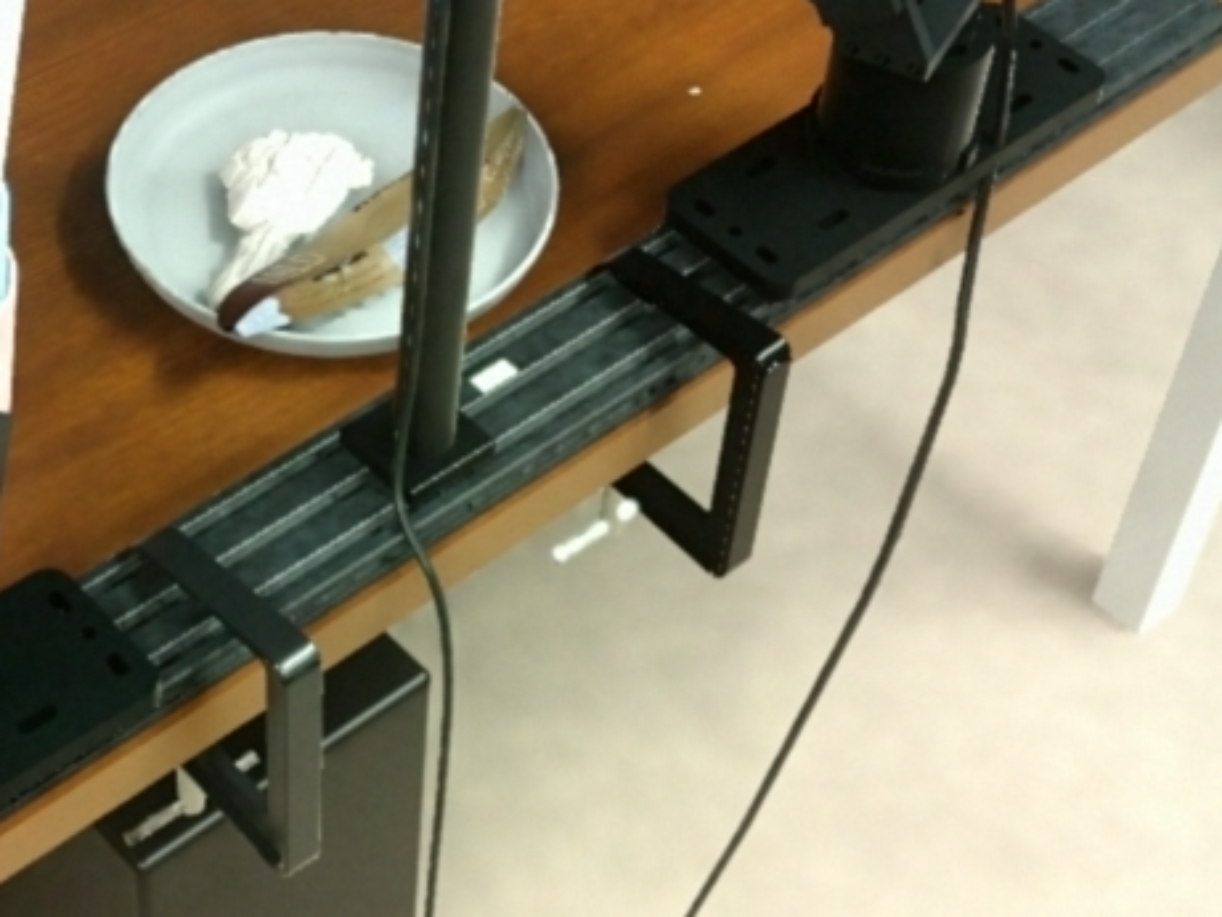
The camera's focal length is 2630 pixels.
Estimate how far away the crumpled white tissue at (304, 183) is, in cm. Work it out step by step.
Physical size: about 6.1 cm
Edges: (220, 179), (367, 187)
Size in the image = sqrt((367 - 220)^2 + (187 - 179)^2) = 147 px
Distance from the camera = focal length * physical size / size in the image = 2630 * 6.1 / 147 = 109.1 cm
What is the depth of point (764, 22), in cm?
117.6
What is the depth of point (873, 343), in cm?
207.8
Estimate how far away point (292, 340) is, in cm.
102.1
